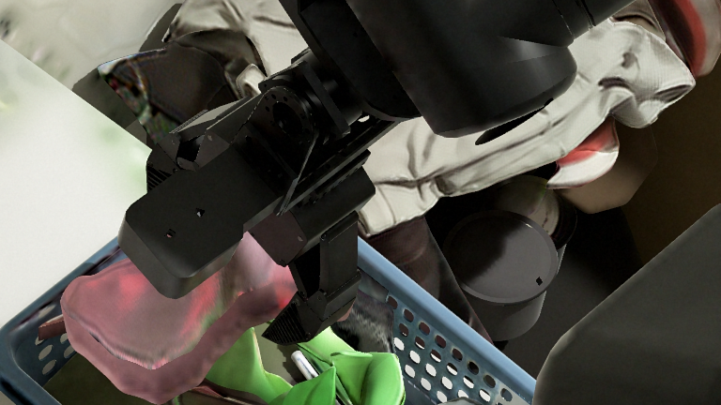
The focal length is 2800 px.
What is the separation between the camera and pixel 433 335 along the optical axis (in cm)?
164.5

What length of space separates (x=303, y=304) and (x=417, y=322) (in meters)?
0.14

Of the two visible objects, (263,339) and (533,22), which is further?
(263,339)

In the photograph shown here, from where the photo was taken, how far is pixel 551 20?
51.12 inches

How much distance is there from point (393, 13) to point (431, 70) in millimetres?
32

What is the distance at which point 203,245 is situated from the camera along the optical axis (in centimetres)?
138.5

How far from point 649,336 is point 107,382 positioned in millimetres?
761

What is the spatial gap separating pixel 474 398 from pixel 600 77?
1.254 feet

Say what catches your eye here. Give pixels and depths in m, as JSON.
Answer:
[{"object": "slim rounded stick", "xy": [308, 375], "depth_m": 1.669}]

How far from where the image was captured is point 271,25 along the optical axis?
1982 mm

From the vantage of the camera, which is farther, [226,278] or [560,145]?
[560,145]

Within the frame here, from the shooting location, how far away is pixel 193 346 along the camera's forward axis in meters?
1.54

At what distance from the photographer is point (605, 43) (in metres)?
1.98

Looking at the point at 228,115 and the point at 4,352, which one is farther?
the point at 4,352

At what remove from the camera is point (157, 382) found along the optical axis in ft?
5.02

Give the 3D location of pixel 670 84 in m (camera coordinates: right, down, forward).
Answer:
(0.224, -0.085, 2.025)

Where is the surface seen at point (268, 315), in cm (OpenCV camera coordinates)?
(-5.2, 6.4, 158.2)

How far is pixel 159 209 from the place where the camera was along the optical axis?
138.7 cm
